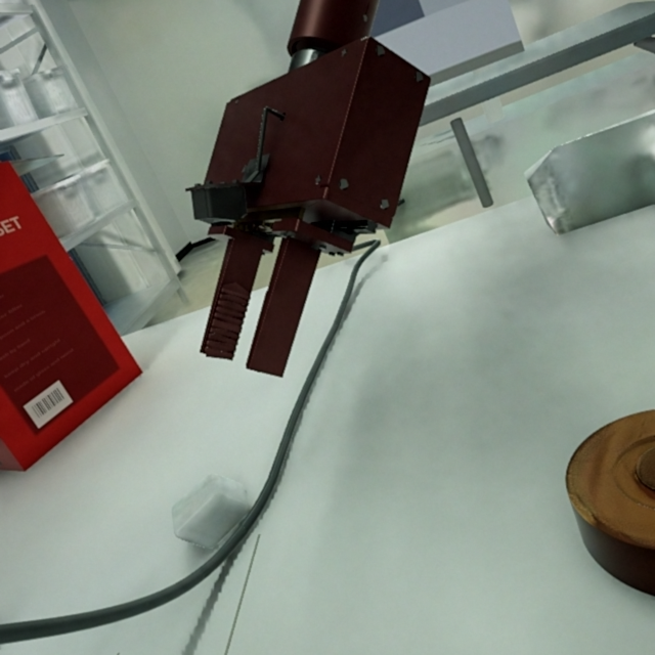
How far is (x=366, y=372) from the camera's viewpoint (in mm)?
468

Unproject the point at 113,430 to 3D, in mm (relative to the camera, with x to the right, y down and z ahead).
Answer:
(-195, 94, 562)

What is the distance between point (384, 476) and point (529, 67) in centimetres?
50.3

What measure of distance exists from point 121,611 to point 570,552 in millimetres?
190

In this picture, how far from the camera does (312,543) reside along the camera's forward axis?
32.1 centimetres

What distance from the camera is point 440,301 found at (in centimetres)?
53.0

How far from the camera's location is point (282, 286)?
333mm

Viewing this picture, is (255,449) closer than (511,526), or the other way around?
(511,526)

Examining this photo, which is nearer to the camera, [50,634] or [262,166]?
[50,634]

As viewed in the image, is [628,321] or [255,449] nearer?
[628,321]

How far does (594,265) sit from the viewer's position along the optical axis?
0.48m

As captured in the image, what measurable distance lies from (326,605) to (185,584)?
0.231ft

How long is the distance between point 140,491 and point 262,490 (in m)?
0.12

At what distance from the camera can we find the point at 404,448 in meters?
0.36

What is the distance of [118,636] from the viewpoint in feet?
1.04

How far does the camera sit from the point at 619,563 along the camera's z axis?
22.6cm

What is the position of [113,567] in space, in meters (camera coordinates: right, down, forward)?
(-0.129, 0.145, 0.373)
